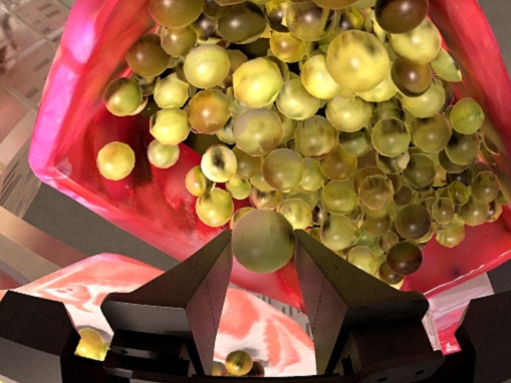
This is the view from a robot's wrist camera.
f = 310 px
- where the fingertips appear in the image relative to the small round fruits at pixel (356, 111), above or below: Below.
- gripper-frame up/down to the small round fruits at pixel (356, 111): Up 4.4 cm.
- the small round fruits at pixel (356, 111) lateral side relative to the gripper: Right.
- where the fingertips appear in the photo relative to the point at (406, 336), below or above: Above.
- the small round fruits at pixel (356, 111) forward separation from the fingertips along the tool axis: 7.4 cm.
